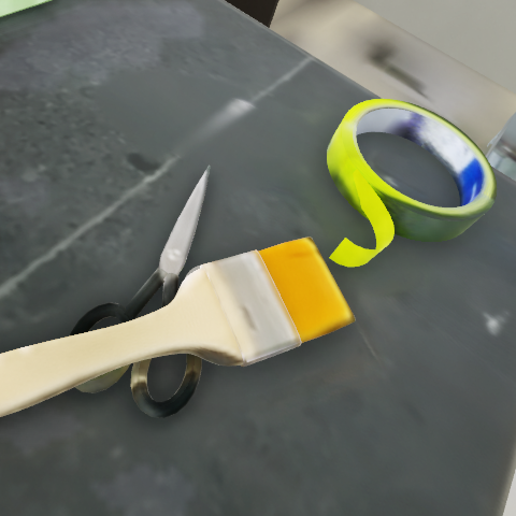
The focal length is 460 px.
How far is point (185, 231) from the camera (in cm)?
22.0
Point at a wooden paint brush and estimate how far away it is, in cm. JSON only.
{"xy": [297, 307], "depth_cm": 19.4}
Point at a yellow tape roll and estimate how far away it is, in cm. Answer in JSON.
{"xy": [479, 173], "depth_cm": 27.0}
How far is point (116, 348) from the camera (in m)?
0.169
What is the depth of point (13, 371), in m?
0.160
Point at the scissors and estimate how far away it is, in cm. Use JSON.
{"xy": [174, 248], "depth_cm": 21.3}
